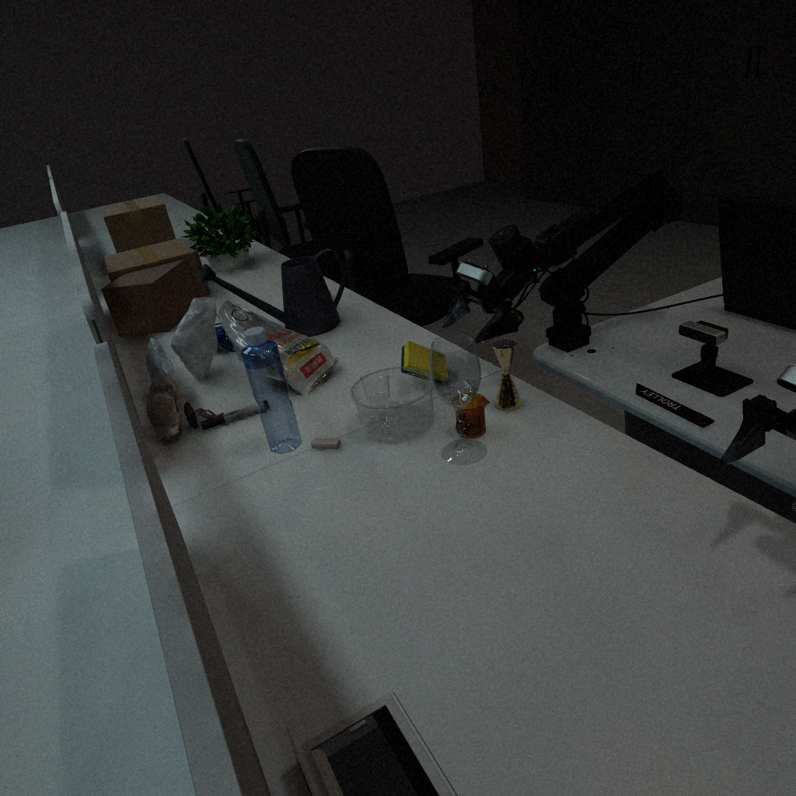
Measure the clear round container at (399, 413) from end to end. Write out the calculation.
Actual size ≈ 13.7 cm
Opposite edges: (357, 413), (432, 394)
Size in the image = √((432 - 357)² + (413 - 394)²) = 77 px
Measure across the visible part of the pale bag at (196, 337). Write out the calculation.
Actual size ≈ 17.3 cm
Opposite edges: (185, 366), (212, 297)
Size in the image = √((212 - 185)² + (366 - 297)²) = 74 px
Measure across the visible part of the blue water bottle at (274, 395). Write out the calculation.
Actual size ≈ 5.9 cm
Opposite edges: (255, 401), (289, 392)
Size in the image = √((289 - 255)² + (401 - 392)²) = 35 px
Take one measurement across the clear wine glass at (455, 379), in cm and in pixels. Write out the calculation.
Actual size ≈ 21.4 cm
Opposite edges: (450, 334), (466, 464)
Size in the image = √((466 - 450)² + (464 - 334)²) = 131 px
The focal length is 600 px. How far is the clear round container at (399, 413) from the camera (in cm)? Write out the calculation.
Depth = focal length × actual size / size in the image = 600 × 13.7 / 77 = 106.8 cm
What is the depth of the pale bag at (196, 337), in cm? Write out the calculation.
Depth = focal length × actual size / size in the image = 600 × 17.3 / 74 = 140.3 cm
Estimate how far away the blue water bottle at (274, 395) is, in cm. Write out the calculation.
Depth = focal length × actual size / size in the image = 600 × 5.9 / 35 = 101.1 cm
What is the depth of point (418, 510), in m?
0.890
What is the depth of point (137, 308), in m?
1.722
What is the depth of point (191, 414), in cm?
119.3
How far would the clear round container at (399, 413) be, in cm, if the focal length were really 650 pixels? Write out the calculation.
Depth = focal length × actual size / size in the image = 650 × 13.7 / 77 = 115.6 cm
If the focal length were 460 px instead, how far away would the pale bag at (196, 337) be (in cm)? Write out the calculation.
Depth = focal length × actual size / size in the image = 460 × 17.3 / 74 = 107.5 cm
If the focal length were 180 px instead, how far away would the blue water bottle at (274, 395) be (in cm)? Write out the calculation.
Depth = focal length × actual size / size in the image = 180 × 5.9 / 35 = 30.3 cm
